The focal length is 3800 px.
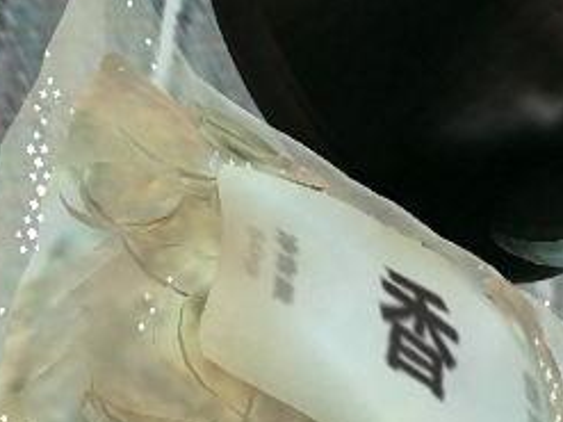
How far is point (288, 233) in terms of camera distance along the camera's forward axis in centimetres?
56.1

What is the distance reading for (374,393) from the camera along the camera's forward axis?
554 mm

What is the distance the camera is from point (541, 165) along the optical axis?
611 mm

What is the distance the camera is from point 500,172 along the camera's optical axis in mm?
611

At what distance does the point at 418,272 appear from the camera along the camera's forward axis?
57.8cm

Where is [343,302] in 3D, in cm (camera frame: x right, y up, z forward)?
(0.9, -1.3, 55.8)

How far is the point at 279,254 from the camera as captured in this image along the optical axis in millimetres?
556

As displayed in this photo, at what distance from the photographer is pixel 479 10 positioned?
597 millimetres

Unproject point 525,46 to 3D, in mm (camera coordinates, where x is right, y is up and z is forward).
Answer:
(38, 26, 598)

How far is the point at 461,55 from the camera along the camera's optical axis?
60.1cm

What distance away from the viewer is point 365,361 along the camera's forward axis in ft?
1.825

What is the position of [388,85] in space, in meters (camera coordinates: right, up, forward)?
(0.017, 0.020, 0.606)
